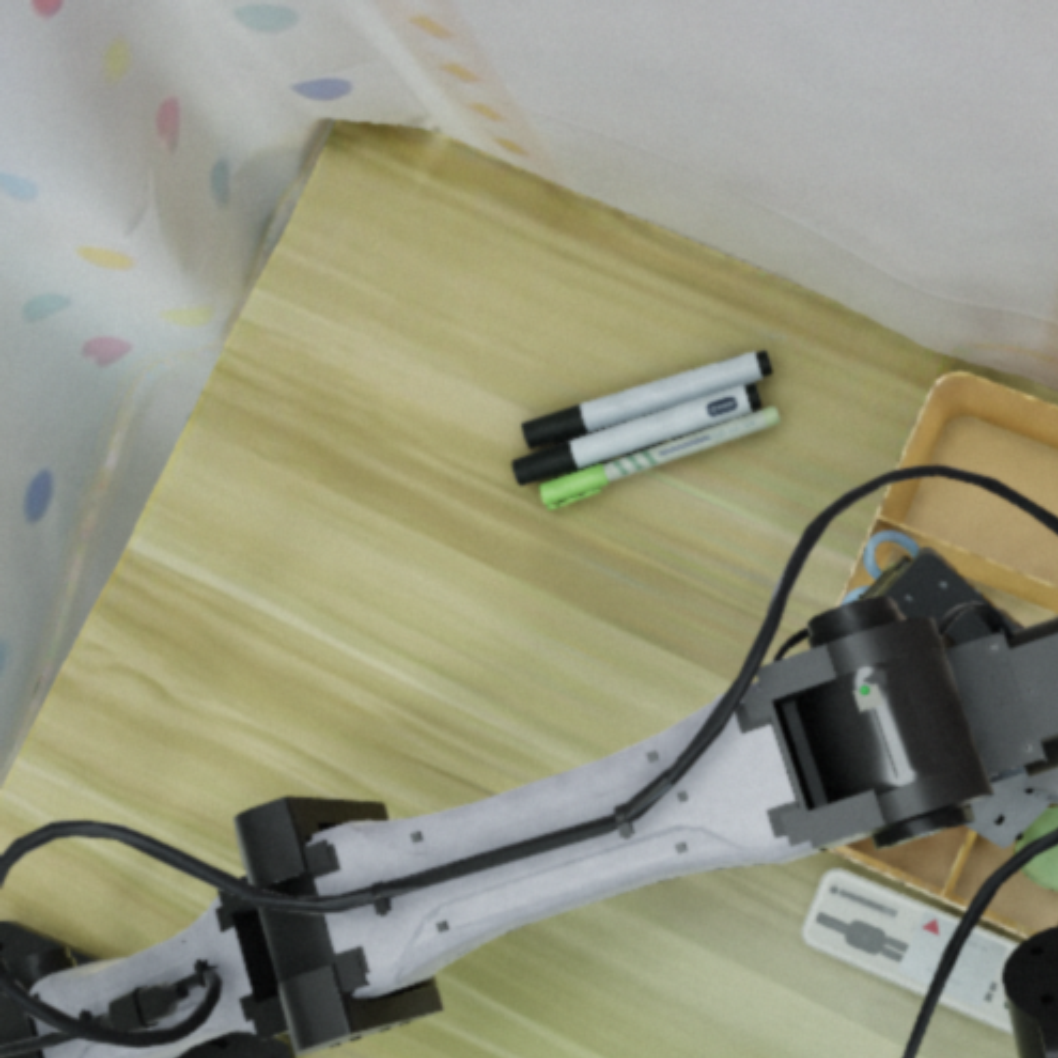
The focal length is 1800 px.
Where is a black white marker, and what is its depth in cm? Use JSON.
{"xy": [676, 387], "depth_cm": 101.1}
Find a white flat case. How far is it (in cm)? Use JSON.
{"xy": [898, 924], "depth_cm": 96.0}
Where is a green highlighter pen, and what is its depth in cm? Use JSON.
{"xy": [676, 449], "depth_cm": 101.4}
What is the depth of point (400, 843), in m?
0.655
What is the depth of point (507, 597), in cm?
103.3
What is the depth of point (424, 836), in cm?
65.4
